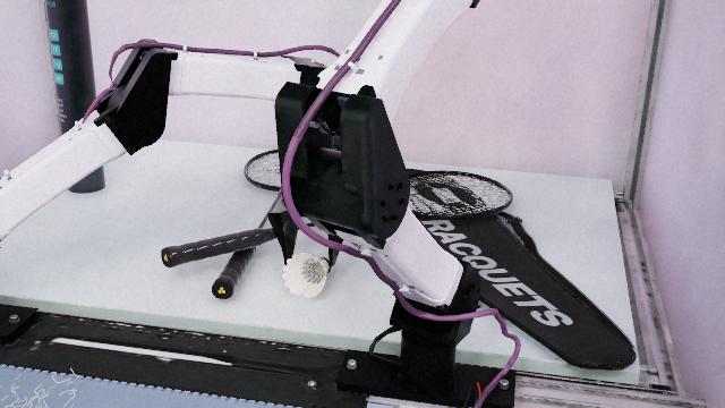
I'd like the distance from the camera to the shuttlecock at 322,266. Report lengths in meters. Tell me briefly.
Looks like 1.20 m.
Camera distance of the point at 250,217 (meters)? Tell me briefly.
About 1.41 m.
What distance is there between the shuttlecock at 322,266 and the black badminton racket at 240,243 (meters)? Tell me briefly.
Looks like 0.12 m.
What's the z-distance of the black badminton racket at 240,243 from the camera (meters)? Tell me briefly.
I'd say 1.21 m.
